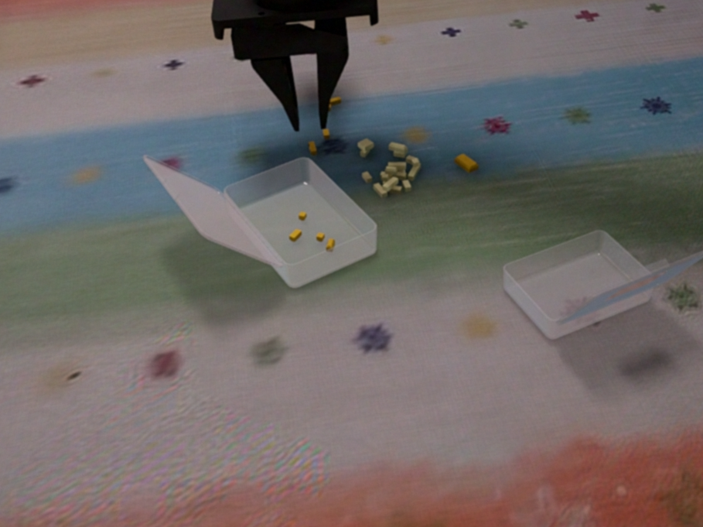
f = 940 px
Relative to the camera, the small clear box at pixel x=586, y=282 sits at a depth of 55.9 cm.
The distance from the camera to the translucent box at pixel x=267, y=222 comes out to 61.7 cm.
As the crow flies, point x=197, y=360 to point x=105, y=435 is 6.7 cm.
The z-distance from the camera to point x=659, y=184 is 62.7 cm.
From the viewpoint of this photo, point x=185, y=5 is 86.5 cm away.
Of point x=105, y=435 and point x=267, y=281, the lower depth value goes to point x=105, y=435.
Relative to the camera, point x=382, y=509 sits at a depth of 45.2 cm.
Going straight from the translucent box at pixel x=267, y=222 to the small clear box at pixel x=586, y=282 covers 20.7 cm.
